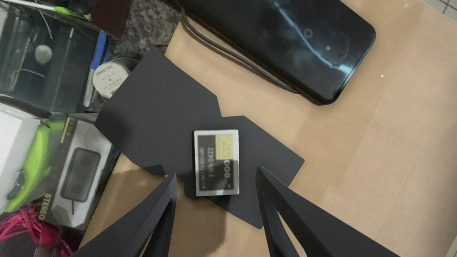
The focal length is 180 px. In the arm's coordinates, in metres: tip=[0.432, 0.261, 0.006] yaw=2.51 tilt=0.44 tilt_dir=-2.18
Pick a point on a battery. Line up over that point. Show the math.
Battery: pixel (215, 179)
Where the gripper would land: (216, 167)
Gap right in the image ≈ -0.001 m
Gap up in the image ≈ -0.008 m
Image right, in the arm's axes = (cos(yaw), sin(yaw)) = (cos(2.51), sin(2.51)) = (-0.807, 0.590)
Image up, in the arm's axes = (-sin(yaw), cos(yaw)) = (-0.590, -0.807)
Move = gap right × image right + gap up × image up = -0.001 × (-0.807, 0.590) + (-0.008) × (-0.590, -0.807) = (0.006, 0.006) m
New position = tip + move = (0.432, 0.261) + (0.006, 0.006) = (0.438, 0.267) m
Length of the move = √(0.006² + 0.006²) = 0.008 m
Lined up before moving (within 0.02 m)? 0.008 < 0.02, so yes
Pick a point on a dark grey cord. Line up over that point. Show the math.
Dark grey cord: pixel (190, 27)
Where the gripper would land: (216, 167)
Gap right in the image ≈ -0.018 m
Gap up in the image ≈ 0.102 m
Image right, in the arm's axes = (cos(yaw), sin(yaw)) = (cos(2.51), sin(2.51)) = (-0.807, 0.590)
Image up, in the arm's axes = (-sin(yaw), cos(yaw)) = (-0.590, -0.807)
Move = gap right × image right + gap up × image up = -0.018 × (-0.807, 0.590) + 0.102 × (-0.590, -0.807) = (-0.046, -0.093) m
New position = tip + move = (0.432, 0.261) + (-0.046, -0.093) = (0.386, 0.168) m
Length of the move = √((-0.046)² + (-0.093)²) = 0.104 m
Lined up before moving (within 0.02 m)? 0.104 ≥ 0.02, so no
